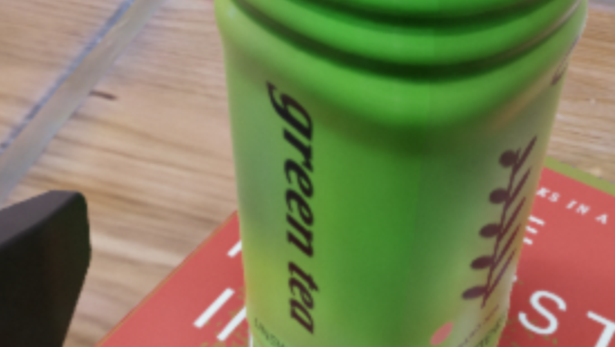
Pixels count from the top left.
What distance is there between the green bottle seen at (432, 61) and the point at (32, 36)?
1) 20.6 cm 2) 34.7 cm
2
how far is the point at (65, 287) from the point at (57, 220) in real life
0.9 cm
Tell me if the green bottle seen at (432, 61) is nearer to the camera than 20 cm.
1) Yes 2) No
1
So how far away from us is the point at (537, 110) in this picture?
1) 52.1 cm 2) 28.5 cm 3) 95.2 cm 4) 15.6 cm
4
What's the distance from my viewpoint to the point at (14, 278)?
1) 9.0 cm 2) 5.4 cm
1
